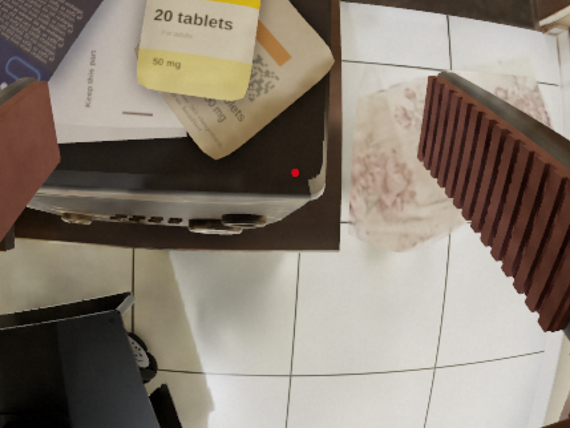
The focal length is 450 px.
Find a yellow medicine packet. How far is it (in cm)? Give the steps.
Location: (215, 17)
Endpoints: (144, 14), (256, 29)
Apparent span = sqrt((256 - 144)^2 + (29 - 14)^2) = 113 px
True span: about 5.7 cm
Distance from the camera = focal length * true span / apparent span = 450 * 5.7 / 113 = 22.7 cm
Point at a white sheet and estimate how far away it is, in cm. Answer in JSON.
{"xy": [87, 134], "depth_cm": 22.1}
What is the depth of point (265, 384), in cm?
110.6
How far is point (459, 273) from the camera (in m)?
1.135
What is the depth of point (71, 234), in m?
0.570
